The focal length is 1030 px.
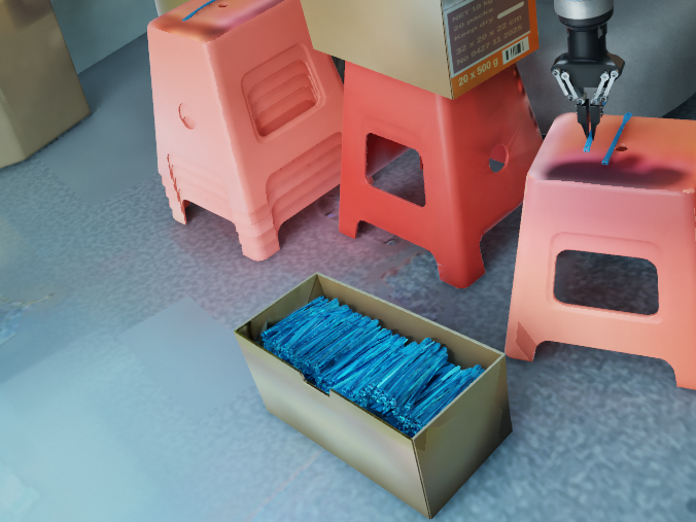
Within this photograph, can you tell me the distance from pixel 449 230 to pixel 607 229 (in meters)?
0.346

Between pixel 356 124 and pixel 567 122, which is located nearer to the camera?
pixel 567 122

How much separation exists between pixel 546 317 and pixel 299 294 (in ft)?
1.226

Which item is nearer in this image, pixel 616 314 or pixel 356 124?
pixel 616 314

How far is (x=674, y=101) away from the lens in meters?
1.941

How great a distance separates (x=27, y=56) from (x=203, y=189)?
67.7 cm

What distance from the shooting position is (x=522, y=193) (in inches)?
70.63

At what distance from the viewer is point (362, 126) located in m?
1.783

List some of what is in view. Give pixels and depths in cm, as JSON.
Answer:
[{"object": "orange stool", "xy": [670, 163], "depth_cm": 140.4}, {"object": "brown cardboard box", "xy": [431, 450], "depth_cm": 132.0}]

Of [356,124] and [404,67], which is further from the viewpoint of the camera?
[356,124]

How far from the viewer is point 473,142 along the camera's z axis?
66.10 inches

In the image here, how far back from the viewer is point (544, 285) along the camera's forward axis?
1515mm

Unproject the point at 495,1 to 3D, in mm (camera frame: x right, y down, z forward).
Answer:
(221, -387, 1542)

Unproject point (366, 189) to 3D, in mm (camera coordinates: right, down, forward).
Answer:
(32, -127, 1841)

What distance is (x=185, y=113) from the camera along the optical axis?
1.866m

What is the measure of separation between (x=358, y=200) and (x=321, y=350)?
0.457 metres

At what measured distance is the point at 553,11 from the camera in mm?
1915

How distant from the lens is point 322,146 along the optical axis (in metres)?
1.941
